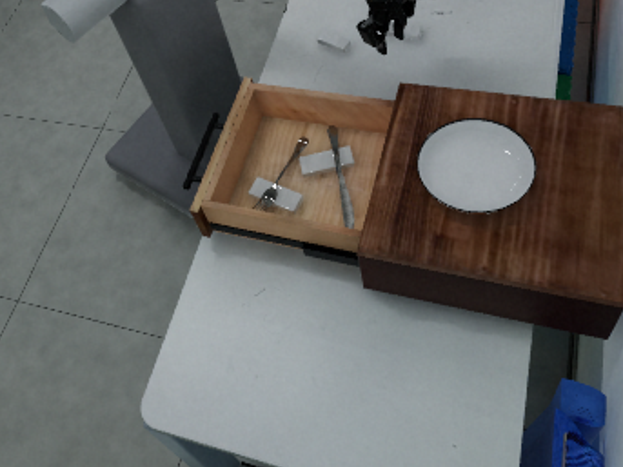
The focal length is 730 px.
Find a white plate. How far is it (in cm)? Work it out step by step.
Pixel: (464, 182)
Endpoints: (416, 166), (535, 166)
Size in pixels = 535 − 416 = 119 px
True size ≈ 17.9 cm
Distance = focal length × true size / size in pixels = 730 × 17.9 / 119 = 109.8 cm
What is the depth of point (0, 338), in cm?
193.8
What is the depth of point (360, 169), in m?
1.341
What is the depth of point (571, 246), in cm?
106.3
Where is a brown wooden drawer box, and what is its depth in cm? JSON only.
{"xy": [578, 206], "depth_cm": 109.6}
